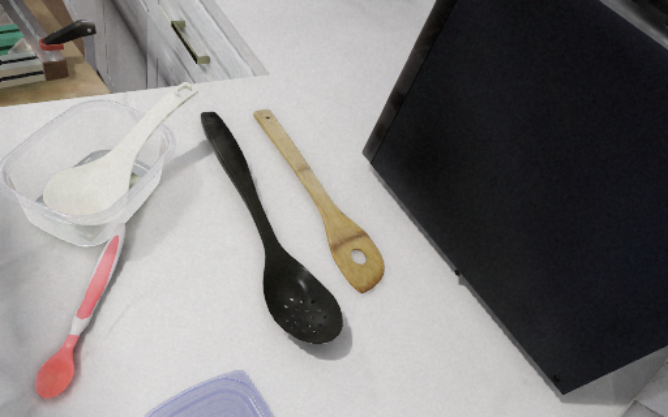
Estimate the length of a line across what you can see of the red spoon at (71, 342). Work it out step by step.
Real size: about 13.7 cm
Edge pixels: (43, 397), (121, 250)
Size in pixels = sqrt((121 - 43)^2 + (397 - 250)^2) = 166 px
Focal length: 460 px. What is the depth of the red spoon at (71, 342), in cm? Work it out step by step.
Distance = focal length * real size / size in pixels = 460 * 13.7 / 166 = 38.0 cm
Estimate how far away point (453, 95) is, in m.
0.480
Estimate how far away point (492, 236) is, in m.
0.493
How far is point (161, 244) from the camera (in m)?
0.480
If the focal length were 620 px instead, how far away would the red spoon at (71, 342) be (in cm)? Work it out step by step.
Distance = focal length * real size / size in pixels = 620 * 13.7 / 166 = 51.2 cm
